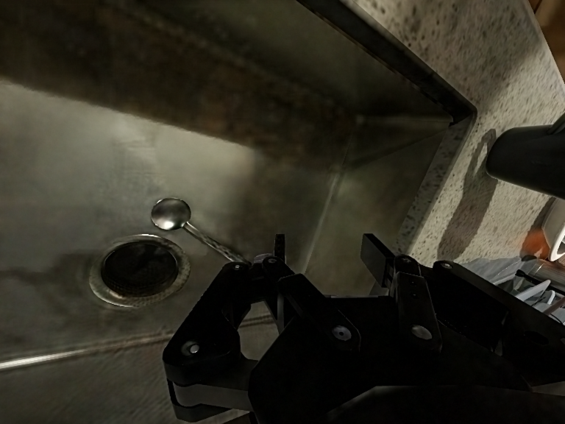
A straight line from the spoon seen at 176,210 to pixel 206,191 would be 4 cm long.
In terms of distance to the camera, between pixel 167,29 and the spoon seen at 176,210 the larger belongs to the spoon seen at 176,210.
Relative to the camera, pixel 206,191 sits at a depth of 27 cm.
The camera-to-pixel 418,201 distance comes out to 24 cm.
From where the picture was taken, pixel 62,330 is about 26 cm away.
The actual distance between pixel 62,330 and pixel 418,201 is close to 44 cm.
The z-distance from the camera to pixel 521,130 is 22 cm.
